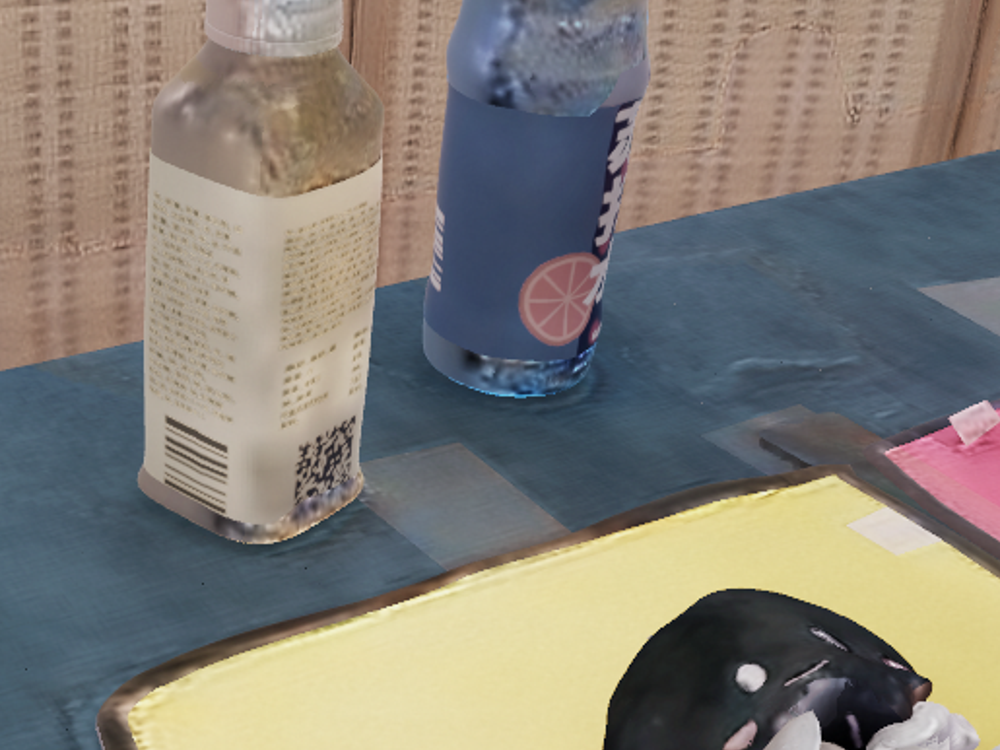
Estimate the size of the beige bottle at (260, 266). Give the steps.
Actual size ≈ 15.4 cm
Edges: (247, 541), (271, 56)
Size in pixels = sqrt((271 - 247)^2 + (541 - 56)^2) = 486 px
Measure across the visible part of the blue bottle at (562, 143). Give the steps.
Actual size ≈ 6.7 cm
Edges: (442, 133), (631, 150)
Size in pixels = sqrt((631 - 442)^2 + (150 - 133)^2) = 190 px
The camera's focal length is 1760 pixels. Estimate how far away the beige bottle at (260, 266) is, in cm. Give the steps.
Depth = focal length * actual size / size in pixels = 1760 * 15.4 / 486 = 55.8 cm
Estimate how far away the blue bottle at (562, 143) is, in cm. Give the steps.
Depth = focal length * actual size / size in pixels = 1760 * 6.7 / 190 = 62.1 cm
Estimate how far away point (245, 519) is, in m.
0.56
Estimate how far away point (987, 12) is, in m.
1.35
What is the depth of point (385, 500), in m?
0.59
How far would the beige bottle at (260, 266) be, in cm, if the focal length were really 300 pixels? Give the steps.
Depth = focal length * actual size / size in pixels = 300 * 15.4 / 486 = 9.5 cm
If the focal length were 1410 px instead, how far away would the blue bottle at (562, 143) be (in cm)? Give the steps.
Depth = focal length * actual size / size in pixels = 1410 * 6.7 / 190 = 49.7 cm
